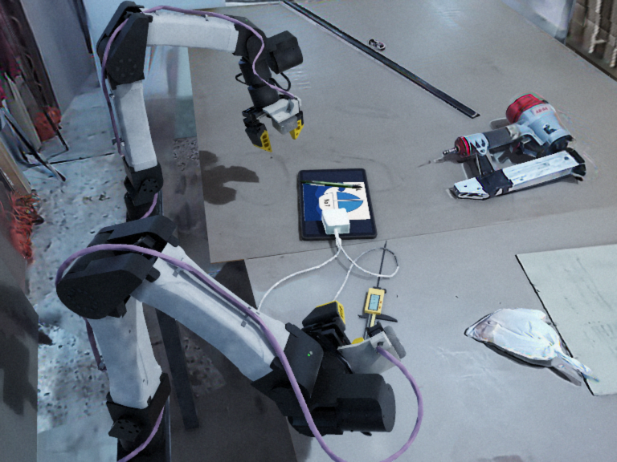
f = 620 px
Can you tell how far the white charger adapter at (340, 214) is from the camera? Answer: 134 cm from the camera.
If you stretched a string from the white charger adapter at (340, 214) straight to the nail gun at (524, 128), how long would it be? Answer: It comes to 55 cm.
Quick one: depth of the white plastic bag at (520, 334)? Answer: Looks like 108 cm.
